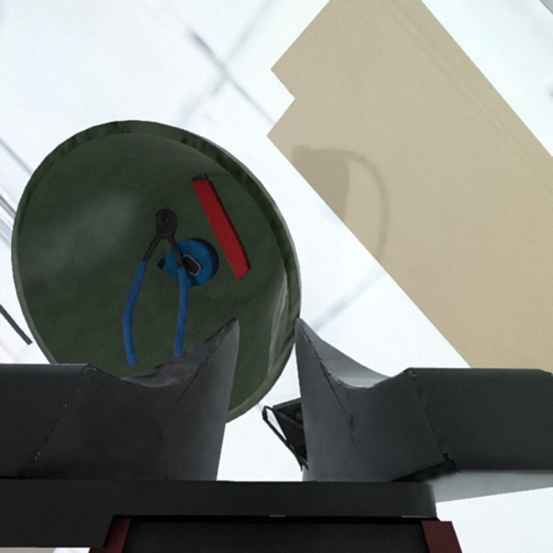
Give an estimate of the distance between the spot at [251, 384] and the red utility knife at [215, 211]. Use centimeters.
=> 21.6 centimeters
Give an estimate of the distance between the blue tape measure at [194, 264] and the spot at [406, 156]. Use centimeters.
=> 28.3 centimeters
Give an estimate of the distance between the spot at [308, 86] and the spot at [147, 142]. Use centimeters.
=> 20.3 centimeters
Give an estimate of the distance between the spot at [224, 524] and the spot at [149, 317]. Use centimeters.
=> 33.3 centimeters
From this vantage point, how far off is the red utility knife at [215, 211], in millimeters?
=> 335 millimeters
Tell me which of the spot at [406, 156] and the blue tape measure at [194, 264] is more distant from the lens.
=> the blue tape measure at [194, 264]
